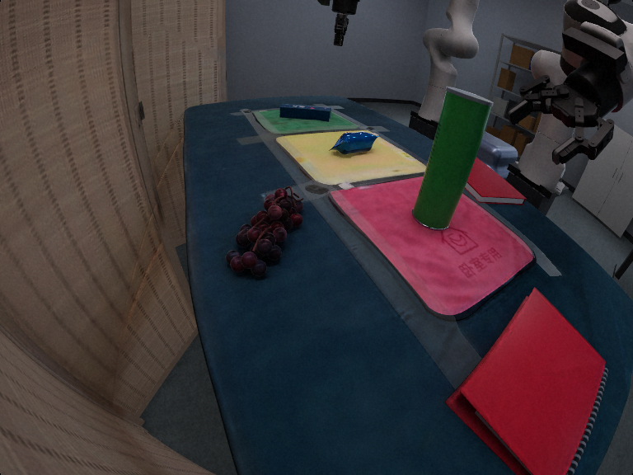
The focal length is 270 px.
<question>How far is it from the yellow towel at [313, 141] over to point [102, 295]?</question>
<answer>approx. 64.4 cm</answer>
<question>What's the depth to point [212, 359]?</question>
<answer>approx. 22.4 cm</answer>
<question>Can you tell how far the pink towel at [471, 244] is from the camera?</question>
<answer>approx. 37.4 cm</answer>
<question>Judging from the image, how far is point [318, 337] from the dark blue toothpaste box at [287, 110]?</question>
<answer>approx. 73.0 cm</answer>
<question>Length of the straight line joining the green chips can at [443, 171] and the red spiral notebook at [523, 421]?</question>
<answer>approx. 31.7 cm</answer>
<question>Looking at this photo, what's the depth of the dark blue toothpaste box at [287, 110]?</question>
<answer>approx. 78.4 cm</answer>
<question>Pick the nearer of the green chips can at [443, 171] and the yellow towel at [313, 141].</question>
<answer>the green chips can</answer>
